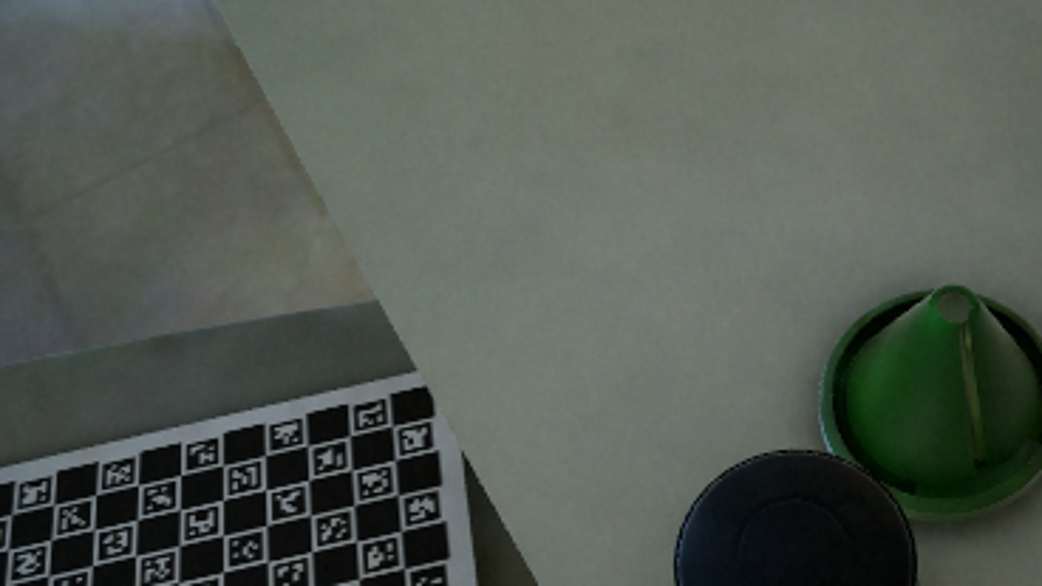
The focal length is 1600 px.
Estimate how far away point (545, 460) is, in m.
0.473
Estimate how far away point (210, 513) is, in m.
0.720
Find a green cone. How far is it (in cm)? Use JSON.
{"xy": [921, 409], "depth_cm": 42.7}
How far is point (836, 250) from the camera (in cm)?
48.8
